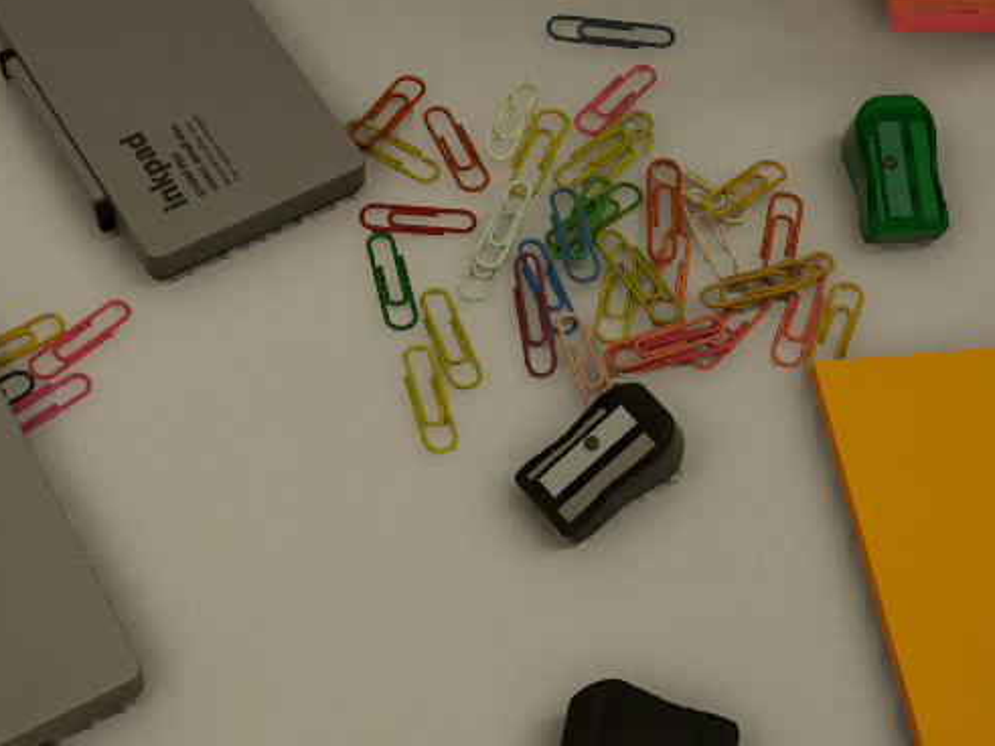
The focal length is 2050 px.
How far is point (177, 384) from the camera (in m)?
0.468
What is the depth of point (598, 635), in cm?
43.3
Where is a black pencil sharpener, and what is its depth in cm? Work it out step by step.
Position in the image: (641, 444)
Edge pixels: (545, 516), (666, 410)
Size in pixels = √((666 − 545)² + (516 − 410)²) = 161 px
Real size ≈ 3.4 cm
Depth = focal length × real size ÷ size in pixels = 2050 × 3.4 ÷ 161 = 43.3 cm
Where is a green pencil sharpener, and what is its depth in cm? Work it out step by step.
Position in the image: (894, 134)
Edge pixels: (881, 95), (903, 242)
Size in pixels = √((903 − 881)² + (242 − 95)²) = 149 px
Real size ≈ 3.6 cm
Depth = focal length × real size ÷ size in pixels = 2050 × 3.6 ÷ 149 = 49.5 cm
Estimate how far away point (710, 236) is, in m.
0.495
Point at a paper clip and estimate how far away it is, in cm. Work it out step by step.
Position in the image: (679, 345)
Edge pixels: (606, 360), (723, 321)
Size in pixels = √((723 − 606)² + (360 − 321)²) = 123 px
Real size ≈ 2.9 cm
Depth = focal length × real size ÷ size in pixels = 2050 × 2.9 ÷ 123 = 48.3 cm
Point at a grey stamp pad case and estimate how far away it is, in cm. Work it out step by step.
Position in the image: (167, 65)
Edge pixels: (62, 162), (271, 31)
Size in pixels = √((271 − 62)² + (162 − 31)²) = 247 px
Real size ≈ 6.4 cm
Depth = focal length × real size ÷ size in pixels = 2050 × 6.4 ÷ 247 = 53.1 cm
